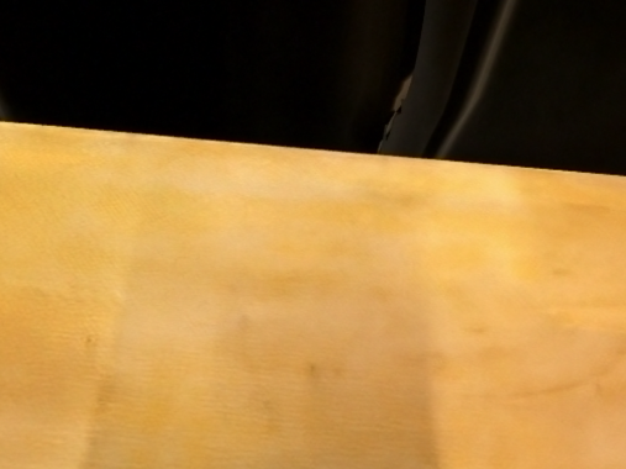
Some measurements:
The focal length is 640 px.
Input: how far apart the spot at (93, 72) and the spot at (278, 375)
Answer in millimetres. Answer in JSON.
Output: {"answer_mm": 151}
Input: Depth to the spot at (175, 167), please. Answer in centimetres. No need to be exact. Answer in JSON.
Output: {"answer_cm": 24}
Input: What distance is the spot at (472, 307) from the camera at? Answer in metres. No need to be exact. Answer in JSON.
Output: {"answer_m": 0.22}
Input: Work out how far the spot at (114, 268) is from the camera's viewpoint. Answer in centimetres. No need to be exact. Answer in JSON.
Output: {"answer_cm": 21}
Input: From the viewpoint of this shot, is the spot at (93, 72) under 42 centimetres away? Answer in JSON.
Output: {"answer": true}
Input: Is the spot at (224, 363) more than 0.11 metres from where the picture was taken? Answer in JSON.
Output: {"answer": true}
